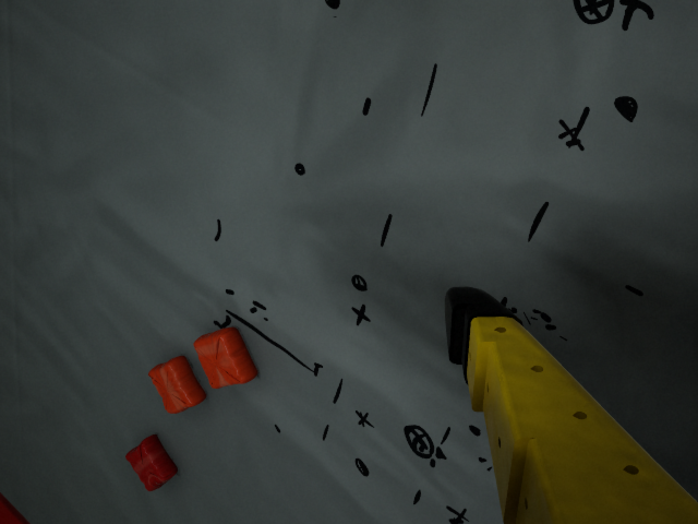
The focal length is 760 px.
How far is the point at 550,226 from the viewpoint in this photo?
182 mm

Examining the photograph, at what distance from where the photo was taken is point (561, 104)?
0.557 ft

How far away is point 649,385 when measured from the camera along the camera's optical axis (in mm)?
180

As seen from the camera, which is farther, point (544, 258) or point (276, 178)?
point (276, 178)

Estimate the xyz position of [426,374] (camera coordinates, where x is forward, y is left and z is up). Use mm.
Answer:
(223, -23, -33)

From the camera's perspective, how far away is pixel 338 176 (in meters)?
0.218

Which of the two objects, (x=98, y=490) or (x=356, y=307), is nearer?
(x=356, y=307)

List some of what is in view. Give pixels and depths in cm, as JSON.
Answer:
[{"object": "orange candy", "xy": [173, 376], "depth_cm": 29.5}]

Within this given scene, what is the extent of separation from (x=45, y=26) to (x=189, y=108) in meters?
0.081

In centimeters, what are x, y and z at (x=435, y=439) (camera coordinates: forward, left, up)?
(23.0, -2.6, -5.4)

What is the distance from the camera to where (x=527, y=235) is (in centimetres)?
18.6

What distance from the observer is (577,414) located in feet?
0.317

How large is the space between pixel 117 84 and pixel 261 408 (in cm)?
12.8

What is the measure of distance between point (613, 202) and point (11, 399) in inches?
14.65

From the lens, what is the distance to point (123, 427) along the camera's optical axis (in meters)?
0.355

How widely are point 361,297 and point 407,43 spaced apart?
7.8cm

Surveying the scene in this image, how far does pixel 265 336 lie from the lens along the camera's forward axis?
0.265 metres

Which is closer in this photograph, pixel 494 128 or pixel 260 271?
pixel 494 128
